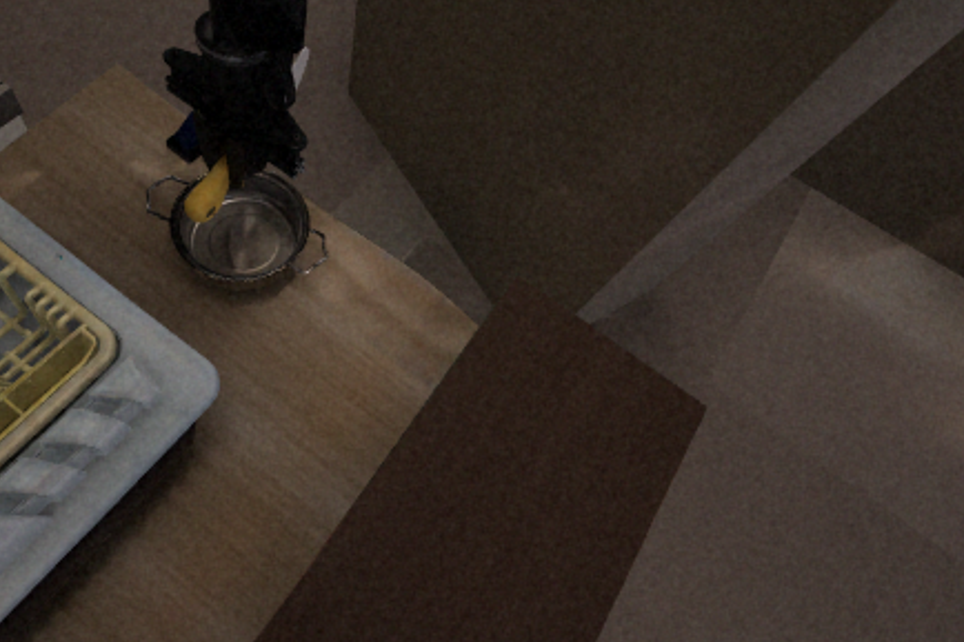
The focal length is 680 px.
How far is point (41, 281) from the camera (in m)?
0.405
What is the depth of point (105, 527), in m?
0.404
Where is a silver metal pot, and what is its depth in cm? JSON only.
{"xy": [232, 254], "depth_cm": 53.1}
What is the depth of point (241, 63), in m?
0.357
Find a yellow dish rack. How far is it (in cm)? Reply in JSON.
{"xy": [16, 429], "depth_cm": 36.8}
